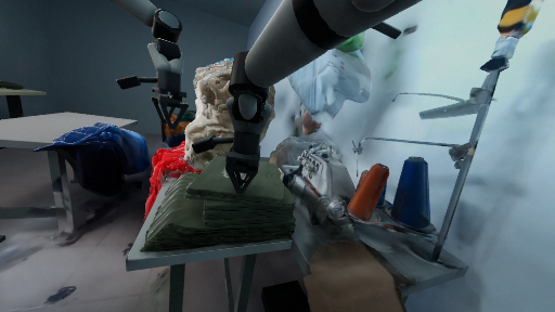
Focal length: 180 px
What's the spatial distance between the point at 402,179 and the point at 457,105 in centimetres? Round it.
about 27 cm
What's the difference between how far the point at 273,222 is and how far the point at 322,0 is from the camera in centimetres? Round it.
about 35 cm
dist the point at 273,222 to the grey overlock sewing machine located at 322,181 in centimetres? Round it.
about 23 cm
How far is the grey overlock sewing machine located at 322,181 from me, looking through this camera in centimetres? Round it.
about 62 cm
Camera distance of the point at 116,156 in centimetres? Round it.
about 127 cm
